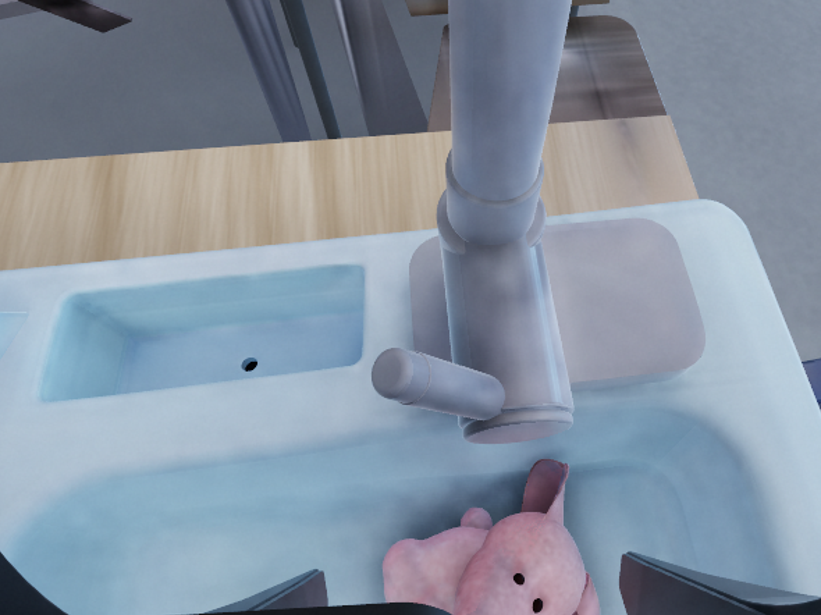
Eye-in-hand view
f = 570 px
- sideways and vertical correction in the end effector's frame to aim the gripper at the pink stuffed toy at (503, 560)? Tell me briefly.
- Move the gripper 0.9 centimetres right and 2.3 centimetres down.
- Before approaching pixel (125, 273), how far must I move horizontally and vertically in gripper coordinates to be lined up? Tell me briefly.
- The gripper should go 11.0 centimetres left and 5.4 centimetres up.
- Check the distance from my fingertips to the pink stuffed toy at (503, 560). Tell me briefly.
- approx 3.5 centimetres
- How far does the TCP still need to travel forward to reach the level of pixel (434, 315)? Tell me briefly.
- Something like 4.9 centimetres.
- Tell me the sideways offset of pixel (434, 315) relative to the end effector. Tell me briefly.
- I'd say 1.0 centimetres left.
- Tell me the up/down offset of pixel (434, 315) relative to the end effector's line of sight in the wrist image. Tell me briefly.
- Should be 4.8 centimetres up.
